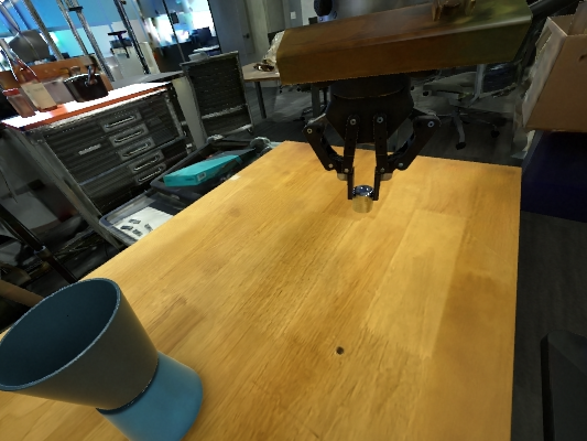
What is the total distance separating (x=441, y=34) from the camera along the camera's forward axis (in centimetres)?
13.3

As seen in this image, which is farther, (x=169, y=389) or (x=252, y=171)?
(x=252, y=171)

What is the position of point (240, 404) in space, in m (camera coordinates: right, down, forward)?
(-0.057, 0.194, 0.256)

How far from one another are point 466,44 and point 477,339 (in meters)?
0.290

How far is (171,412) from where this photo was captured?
223 millimetres

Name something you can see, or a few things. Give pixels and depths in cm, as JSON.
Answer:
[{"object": "blue cup", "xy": [176, 388], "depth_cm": 23.0}, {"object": "shiny metal cylinder", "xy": [365, 191], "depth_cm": 32.9}]

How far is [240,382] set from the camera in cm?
27.3

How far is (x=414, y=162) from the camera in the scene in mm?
597

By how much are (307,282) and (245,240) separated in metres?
0.154

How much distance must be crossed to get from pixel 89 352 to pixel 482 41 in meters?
0.282

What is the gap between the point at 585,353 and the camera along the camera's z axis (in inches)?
11.38

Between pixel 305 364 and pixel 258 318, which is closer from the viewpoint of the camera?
pixel 305 364

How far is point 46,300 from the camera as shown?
0.586ft

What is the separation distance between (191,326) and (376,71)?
1.163 ft

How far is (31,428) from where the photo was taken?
25.9 cm

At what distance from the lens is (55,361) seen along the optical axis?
0.593ft

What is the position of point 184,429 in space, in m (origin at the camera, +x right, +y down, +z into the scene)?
(-0.108, 0.206, 0.238)

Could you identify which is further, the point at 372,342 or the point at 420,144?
the point at 372,342
